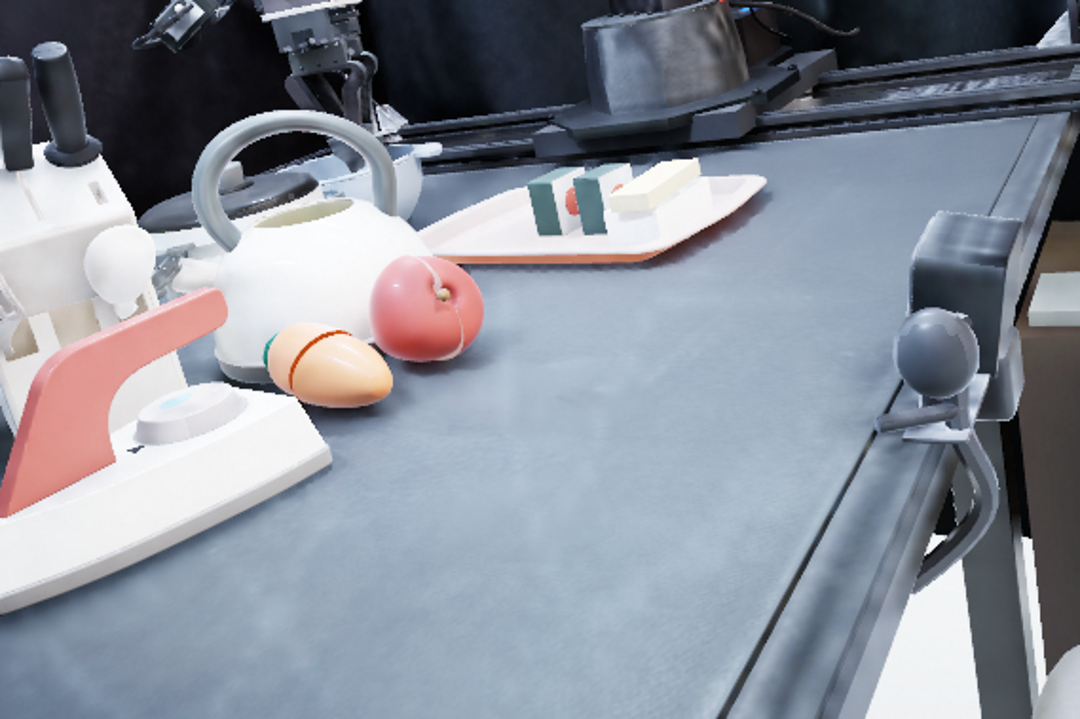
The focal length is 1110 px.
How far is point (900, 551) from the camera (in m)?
0.32
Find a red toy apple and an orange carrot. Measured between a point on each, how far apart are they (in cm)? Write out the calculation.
Red toy apple: pixel (426, 287), depth: about 50.1 cm
Orange carrot: pixel (304, 363), depth: about 47.9 cm
Difference across the image: about 5.8 cm
Depth difference = 50.1 - 47.9 = 2.2 cm
Total distance = sqrt(difference across the image^2 + depth difference^2) = sqrt(5.8^2 + 2.2^2) = 6.2 cm
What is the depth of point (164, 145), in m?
1.03
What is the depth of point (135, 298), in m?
0.49
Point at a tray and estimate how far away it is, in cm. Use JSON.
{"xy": [460, 232], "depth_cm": 76.2}
